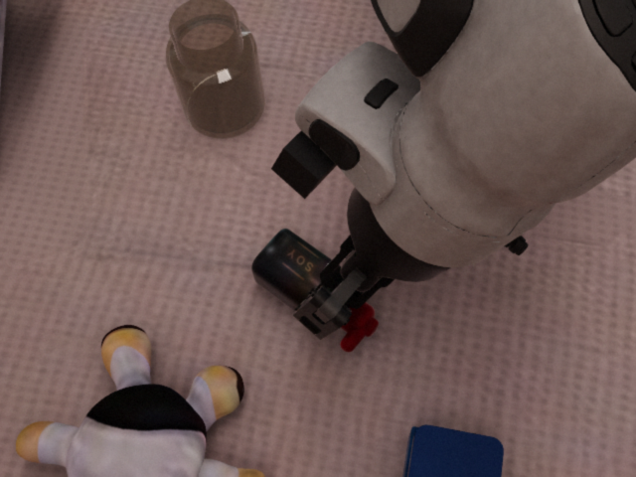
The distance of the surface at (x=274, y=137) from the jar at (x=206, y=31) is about 10.8 cm.
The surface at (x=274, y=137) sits 68.8 cm from the camera.
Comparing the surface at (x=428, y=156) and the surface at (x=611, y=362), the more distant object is the surface at (x=611, y=362).
